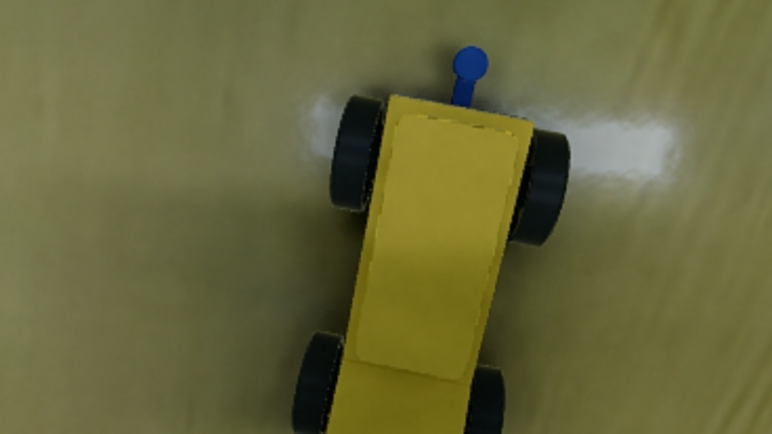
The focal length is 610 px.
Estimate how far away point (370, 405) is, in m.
0.141
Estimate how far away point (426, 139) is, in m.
0.126
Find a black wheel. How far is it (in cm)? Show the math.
Position in the image: (355, 128)
Endpoints: (345, 209), (367, 96)
Size in the image = √((367 − 345)² + (209 − 96)²) = 115 px
Actual size ≈ 2.6 cm
Depth = focal length × actual size ÷ size in the image = 610 × 2.6 ÷ 115 = 13.8 cm
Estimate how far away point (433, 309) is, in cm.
13.5
